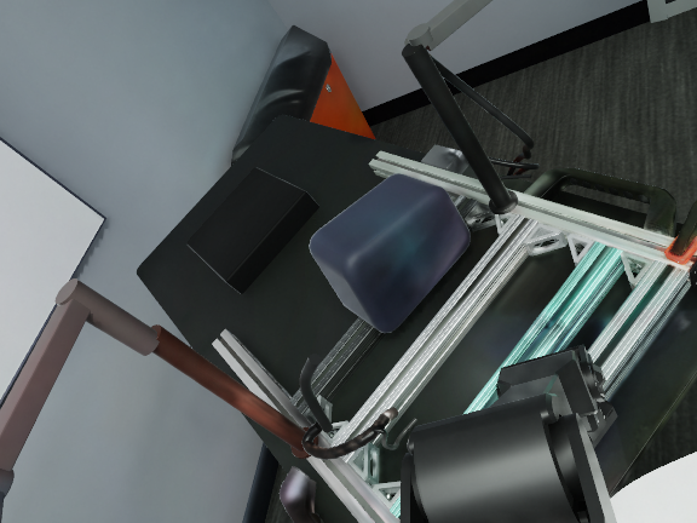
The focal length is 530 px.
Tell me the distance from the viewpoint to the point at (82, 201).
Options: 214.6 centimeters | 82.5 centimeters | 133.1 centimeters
133.1 centimeters
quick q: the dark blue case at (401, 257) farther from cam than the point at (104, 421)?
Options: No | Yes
No
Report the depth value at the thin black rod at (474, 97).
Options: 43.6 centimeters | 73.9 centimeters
73.9 centimeters
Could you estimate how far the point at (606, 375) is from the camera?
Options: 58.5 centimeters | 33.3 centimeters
58.5 centimeters
